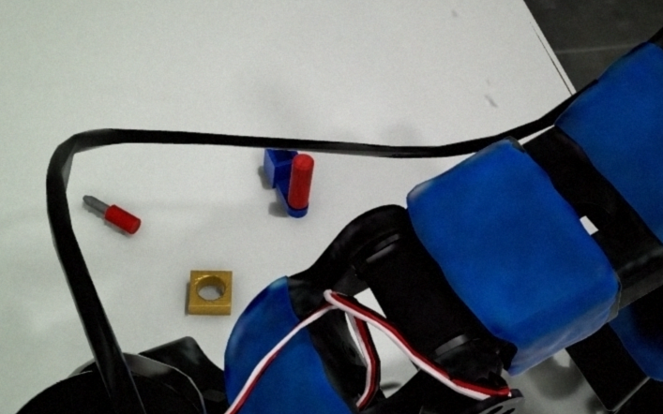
Now find how far the bolt seen at (122, 223) is from the crank seen at (291, 181).
Options: 9.6 centimeters | 20.9 centimeters
9.6 centimeters
Depth reading at the bolt seen at (122, 223)?
Options: 44.0 centimeters | 263.1 centimeters | 79.8 centimeters | 144.9 centimeters
44.0 centimeters
Depth-wise, pixel (444, 398) or the crank seen at (291, 181): which comes first?
Options: pixel (444, 398) | the crank seen at (291, 181)
pixel (444, 398)
If I'm looking through this camera, how far away is the block seen at (220, 307)?
Options: 41.5 centimeters | 19.3 centimeters
41.5 centimeters
From this vantage point, how far off is pixel (261, 180)?
Options: 105.6 centimeters | 48.0 centimeters | 71.2 centimeters
48.0 centimeters
Depth-wise, which is further back, pixel (78, 138) or pixel (156, 161)?
Options: pixel (156, 161) | pixel (78, 138)
pixel (156, 161)
